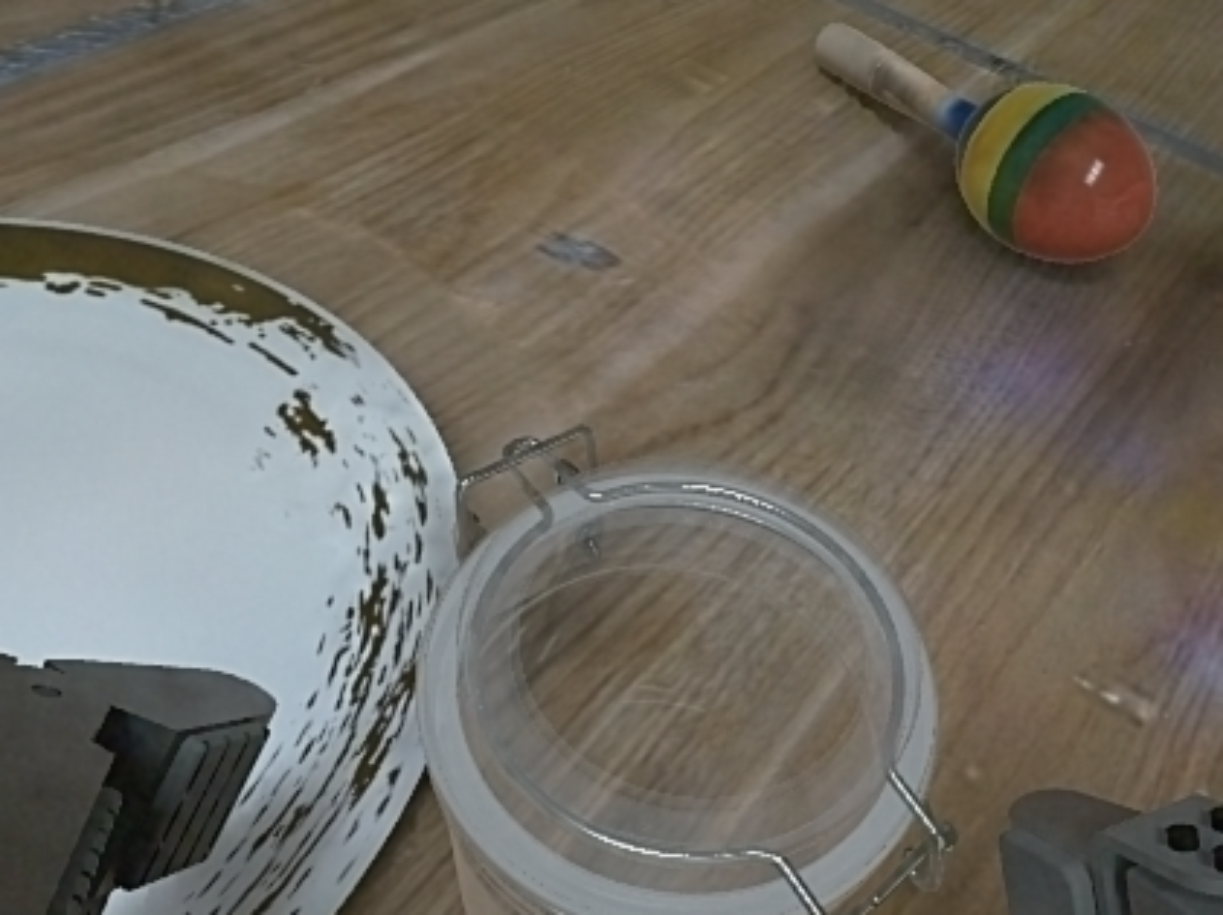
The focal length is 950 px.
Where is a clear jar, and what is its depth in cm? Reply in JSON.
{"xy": [736, 628], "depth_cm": 13.9}
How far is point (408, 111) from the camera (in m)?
0.366
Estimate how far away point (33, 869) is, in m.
0.077
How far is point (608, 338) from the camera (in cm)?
30.7
